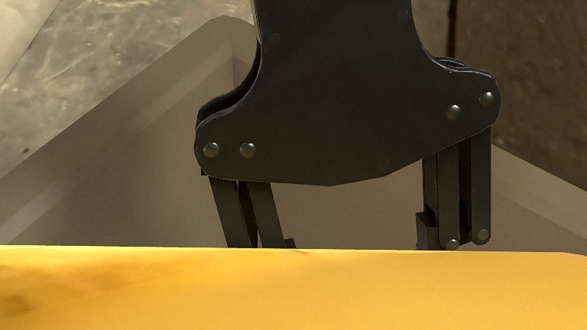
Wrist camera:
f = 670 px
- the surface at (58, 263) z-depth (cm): 15
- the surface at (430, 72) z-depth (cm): 19
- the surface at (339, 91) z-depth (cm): 19
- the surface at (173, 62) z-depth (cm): 34
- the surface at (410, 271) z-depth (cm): 16
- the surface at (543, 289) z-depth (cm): 16
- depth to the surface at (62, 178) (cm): 28
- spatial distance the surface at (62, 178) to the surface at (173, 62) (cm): 9
